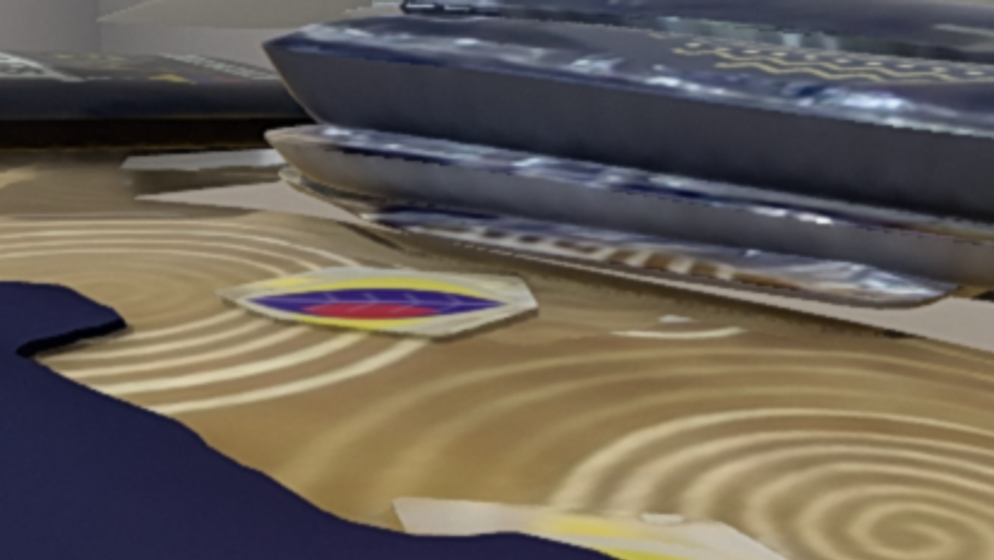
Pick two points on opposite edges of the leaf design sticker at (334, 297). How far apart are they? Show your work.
Real span ≈ 7.1 cm
Edges: (213, 290), (534, 309)
Span in the image = √((534 − 213)² + (309 − 290)²) = 322 px
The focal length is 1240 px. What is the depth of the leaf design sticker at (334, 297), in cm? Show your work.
Distance from the camera = focal length × real span ÷ span in the image = 1240 × 7.1 ÷ 322 = 27.3 cm
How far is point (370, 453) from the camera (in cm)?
19.7
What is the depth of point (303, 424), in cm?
20.7
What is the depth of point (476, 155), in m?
0.318
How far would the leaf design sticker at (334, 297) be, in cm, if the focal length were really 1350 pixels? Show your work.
Distance from the camera = focal length × real span ÷ span in the image = 1350 × 7.1 ÷ 322 = 29.8 cm
